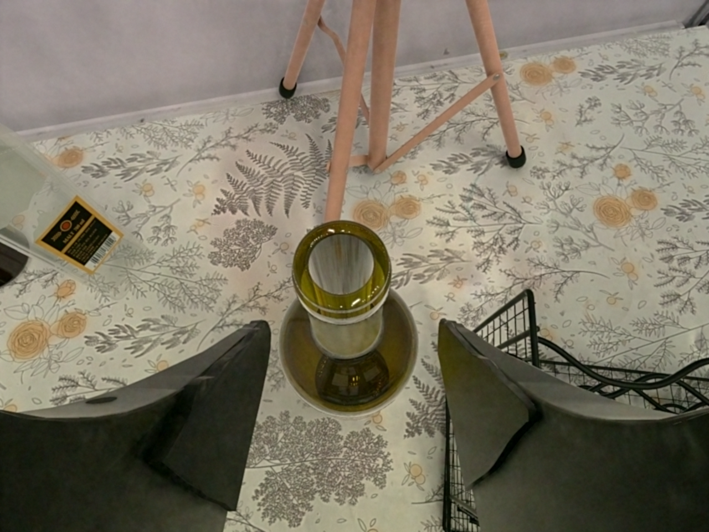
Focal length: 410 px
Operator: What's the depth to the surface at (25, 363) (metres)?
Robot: 0.394 m.
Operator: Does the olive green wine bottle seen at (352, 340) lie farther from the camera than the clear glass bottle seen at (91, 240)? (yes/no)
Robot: No.
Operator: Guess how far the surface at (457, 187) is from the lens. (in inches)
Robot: 18.2 in.
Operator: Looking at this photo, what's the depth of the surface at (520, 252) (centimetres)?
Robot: 43.3 cm.
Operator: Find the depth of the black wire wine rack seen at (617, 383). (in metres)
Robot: 0.196 m.
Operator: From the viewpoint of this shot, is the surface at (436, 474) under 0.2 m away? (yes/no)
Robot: No.
